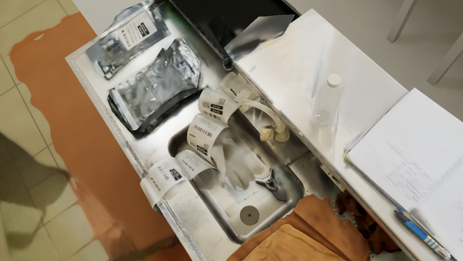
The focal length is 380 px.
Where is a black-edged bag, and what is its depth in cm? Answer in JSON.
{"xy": [152, 128], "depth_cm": 141.5}
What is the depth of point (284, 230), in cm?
109.1
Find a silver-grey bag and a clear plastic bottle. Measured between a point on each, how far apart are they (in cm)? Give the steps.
Silver-grey bag: pixel (172, 68), depth ≈ 150.2 cm
Clear plastic bottle: pixel (326, 113), depth ≈ 100.0 cm
Offset in the image plane ≈ 46.7 cm
Depth offset = 150.2 - 100.0 = 50.2 cm
Total distance = sqrt(offset in the image plane^2 + depth offset^2) = sqrt(46.7^2 + 50.2^2) = 68.6 cm
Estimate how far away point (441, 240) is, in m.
0.906
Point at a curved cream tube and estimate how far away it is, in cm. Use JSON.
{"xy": [258, 105], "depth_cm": 116.4}
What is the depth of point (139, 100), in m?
1.464
